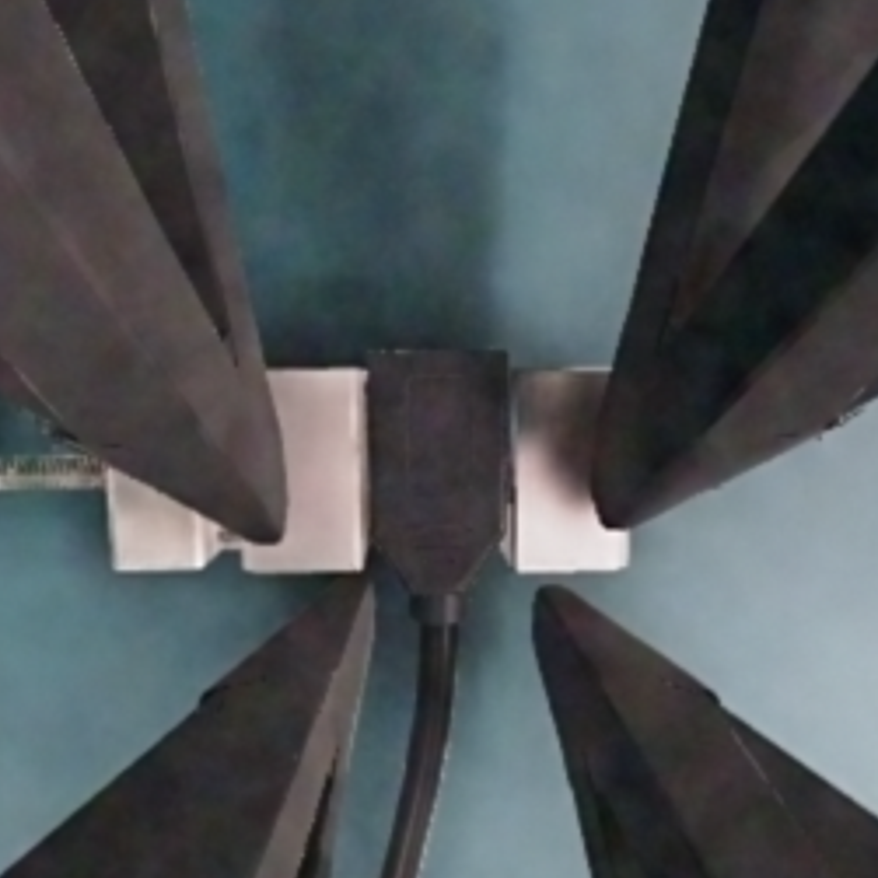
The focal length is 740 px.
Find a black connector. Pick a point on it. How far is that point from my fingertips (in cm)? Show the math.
Where the fingertips would meet: pixel (455, 613), depth ≈ 9.7 cm
Black connector: pixel (421, 421), depth ≈ 9.0 cm
Ahead = object depth − fingertip depth = 9.0 − 9.7 = -0.7 cm
Right of the fingertips ≈ -0.4 cm
Down from the fingertips ≈ -2.5 cm
Straight-line distance = √(ahead² + right² + down²) = √((-0.7)² + (-0.4)² + (-2.5)²) = 2.6 cm
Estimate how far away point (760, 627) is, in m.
0.114
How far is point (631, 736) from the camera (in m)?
0.066
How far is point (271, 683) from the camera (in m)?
0.072
